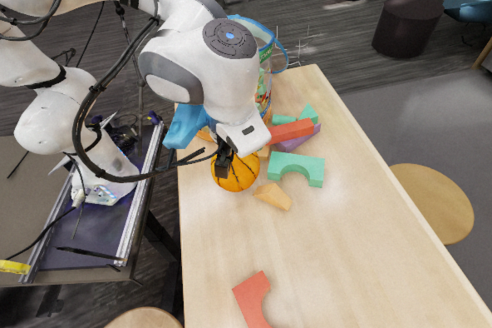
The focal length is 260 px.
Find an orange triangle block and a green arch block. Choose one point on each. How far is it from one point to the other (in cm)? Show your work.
Orange triangle block: pixel (266, 191), depth ≈ 68.3 cm
Green arch block: pixel (315, 172), depth ≈ 71.4 cm
Difference across the image ≈ 14.2 cm
Depth difference = 71.4 − 68.3 = 3.1 cm
Total distance = √(difference across the image² + depth difference²) = √(14.2² + 3.1²) = 14.5 cm
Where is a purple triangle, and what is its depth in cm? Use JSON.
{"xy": [288, 148], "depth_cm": 79.4}
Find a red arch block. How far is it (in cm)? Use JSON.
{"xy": [248, 297], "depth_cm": 53.7}
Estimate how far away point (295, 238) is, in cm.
64.3
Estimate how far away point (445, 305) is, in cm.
52.8
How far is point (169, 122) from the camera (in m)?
2.356
